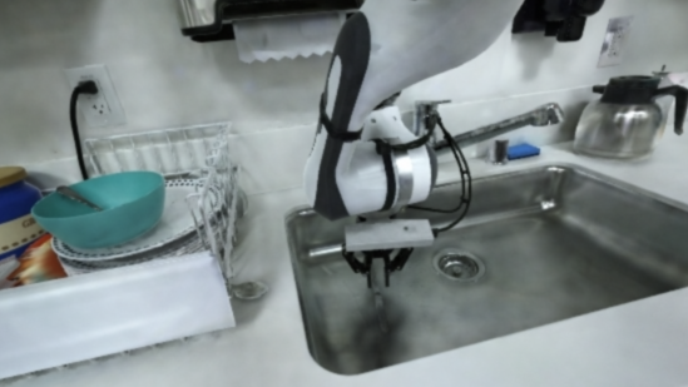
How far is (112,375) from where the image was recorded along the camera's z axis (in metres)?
0.353

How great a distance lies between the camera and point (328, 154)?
0.342 meters

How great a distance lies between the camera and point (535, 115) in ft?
2.099

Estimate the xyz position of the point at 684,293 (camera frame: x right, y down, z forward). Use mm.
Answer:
(434, 129, 425)

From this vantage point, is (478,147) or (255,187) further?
(478,147)

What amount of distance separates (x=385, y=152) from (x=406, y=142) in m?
0.044

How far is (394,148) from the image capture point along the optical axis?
15.87 inches

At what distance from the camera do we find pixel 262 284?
46.9cm

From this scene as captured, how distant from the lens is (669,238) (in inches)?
25.29

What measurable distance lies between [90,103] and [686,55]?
60.21 inches

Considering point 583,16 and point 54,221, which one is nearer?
point 54,221

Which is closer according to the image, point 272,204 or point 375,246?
point 375,246

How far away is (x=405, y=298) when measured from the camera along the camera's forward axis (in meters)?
0.629

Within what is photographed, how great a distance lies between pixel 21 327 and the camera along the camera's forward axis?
0.304 metres

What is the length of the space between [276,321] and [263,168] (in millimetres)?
426

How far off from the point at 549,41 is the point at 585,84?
188 millimetres

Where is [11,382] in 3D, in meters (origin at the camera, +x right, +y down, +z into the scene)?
(-0.393, 0.224, 0.349)
